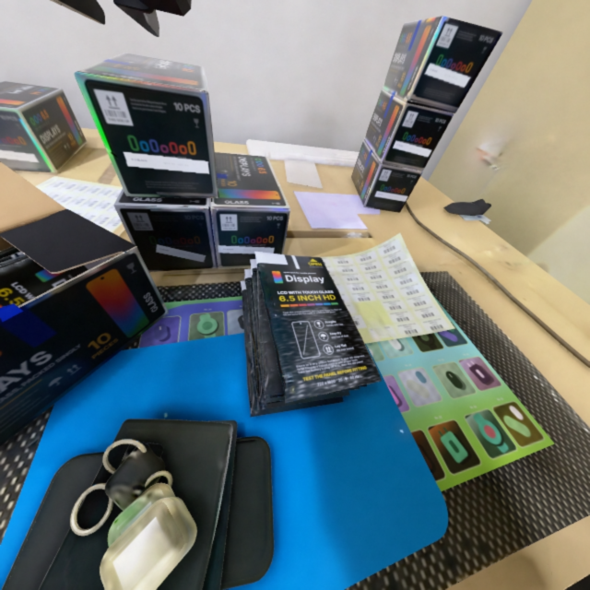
true distance the green printed sheet located at 447,377 to the open cardboard box located at 65,347:
39.3 cm
estimated depth of the black packaging located at 306,299:
24.6 cm
the off-white flat strip located at 301,172 range from camera:
62.9 cm
